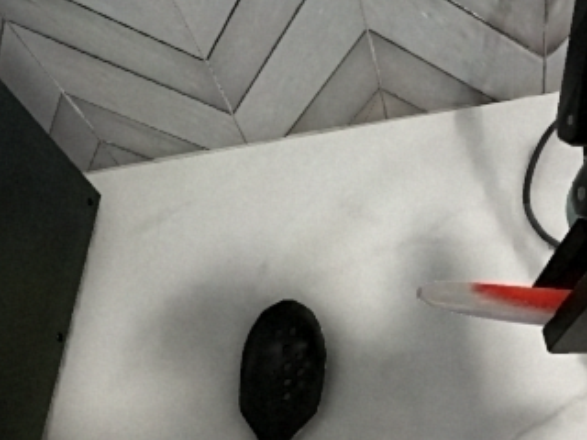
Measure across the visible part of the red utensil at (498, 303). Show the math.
Real span ~ 3.7 cm
Edge pixels: (416, 297), (557, 308)
Span in pixels = sqrt((557 - 416)**2 + (308 - 297)**2) = 141 px
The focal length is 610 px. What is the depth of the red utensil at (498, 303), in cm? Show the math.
Depth = focal length * real span / span in pixels = 610 * 3.7 / 141 = 16.0 cm
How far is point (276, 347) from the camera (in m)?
0.482
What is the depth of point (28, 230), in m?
0.499
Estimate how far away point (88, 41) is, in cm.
53.7
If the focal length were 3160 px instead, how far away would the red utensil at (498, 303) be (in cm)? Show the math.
Depth = focal length * real span / span in pixels = 3160 * 3.7 / 141 = 82.9 cm
